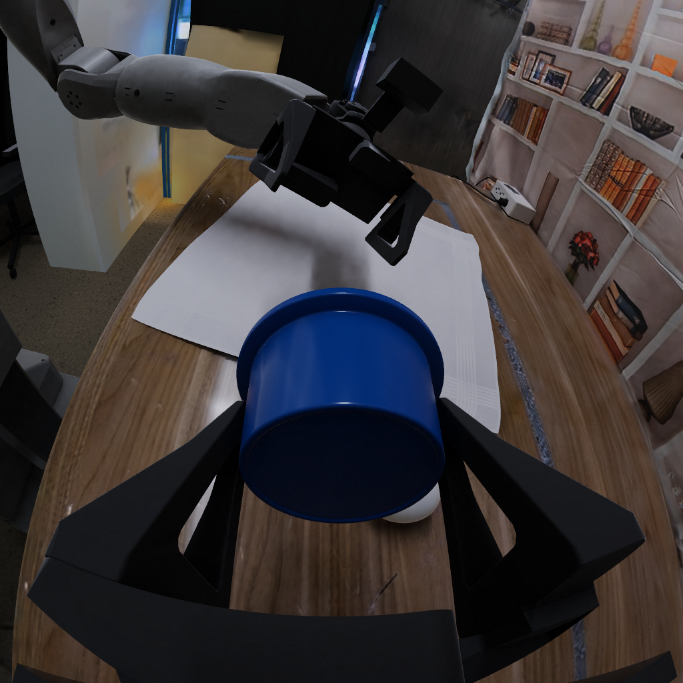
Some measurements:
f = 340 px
**Question:** Depth estimate for the white power strip box at <521, 205>, please. (Unit: cm)
**Answer:** 70.6

**Question:** Depth order question: does the spot at <589, 159> come after the spot at <611, 459> going away from the camera?
**Answer:** yes

**Question:** From where this photo was taken, how far away is the spot at <17, 532>? (Unit: cm)
**Answer:** 63.4

**Question:** For the log: distance between the spot at <415, 112> and the white power strip box at <521, 205>? (Unit: cm)
**Answer:** 63.0

